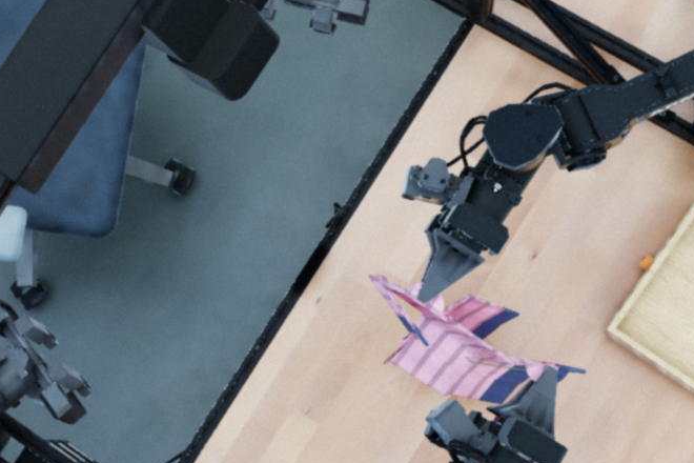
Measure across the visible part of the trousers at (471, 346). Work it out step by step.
True size ≈ 13.4 cm
Opposite edges: (460, 396), (482, 299)
Size in pixels = √((482 − 460)² + (396 − 299)²) = 99 px
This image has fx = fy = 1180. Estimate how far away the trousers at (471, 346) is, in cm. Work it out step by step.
Distance from the camera = focal length × true size ÷ size in pixels = 1180 × 13.4 ÷ 99 = 159.7 cm
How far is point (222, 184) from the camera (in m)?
2.65
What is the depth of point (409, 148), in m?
1.67
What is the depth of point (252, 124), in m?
2.66
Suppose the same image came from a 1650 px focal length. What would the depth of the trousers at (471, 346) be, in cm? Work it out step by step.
Distance from the camera = focal length × true size ÷ size in pixels = 1650 × 13.4 ÷ 99 = 223.3 cm
